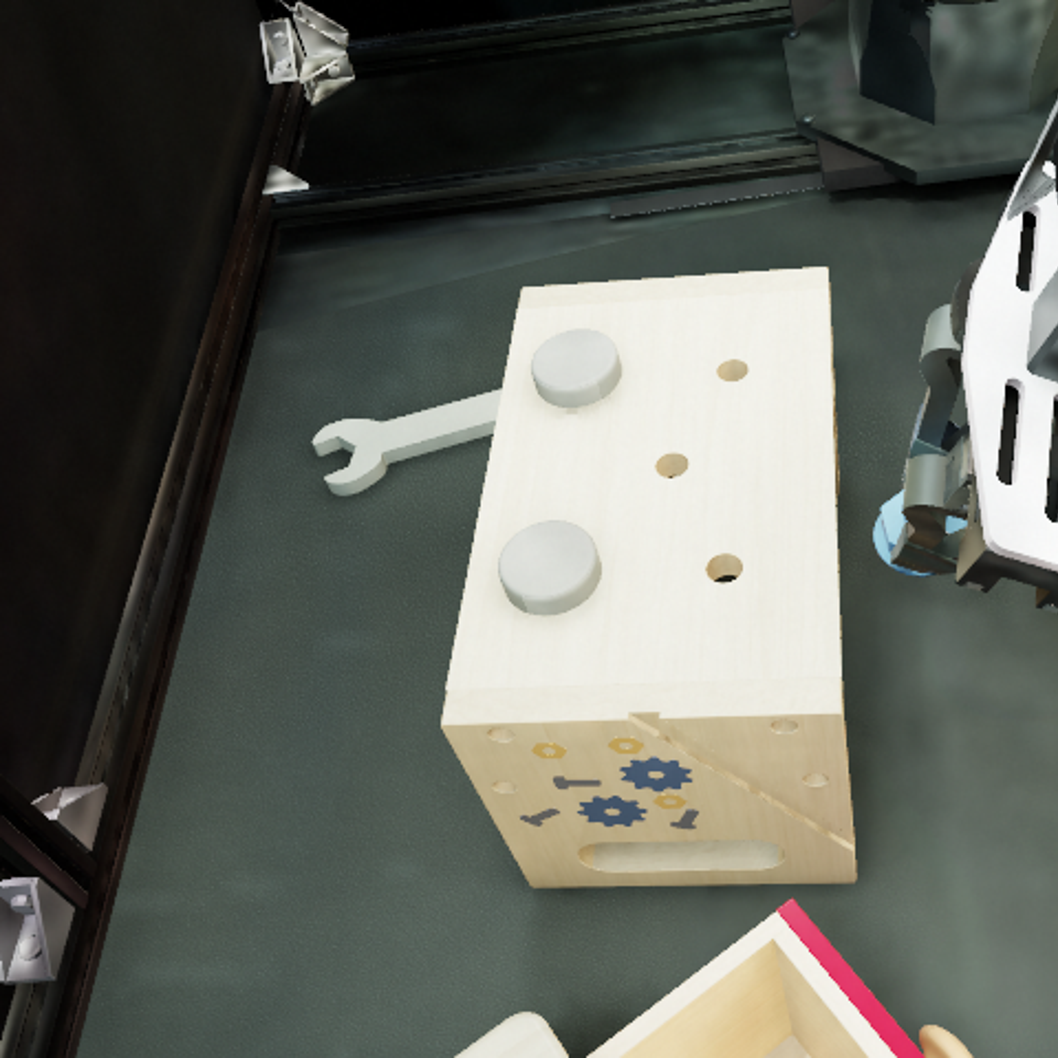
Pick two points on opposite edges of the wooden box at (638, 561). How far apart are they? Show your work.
Physical size: about 23.7 cm
Opposite edges: (626, 280), (652, 885)
Size in the image = sqrt((652 - 626)^2 + (885 - 280)^2) = 606 px
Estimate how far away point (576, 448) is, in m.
0.482
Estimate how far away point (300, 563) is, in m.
0.634
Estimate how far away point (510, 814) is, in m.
0.462
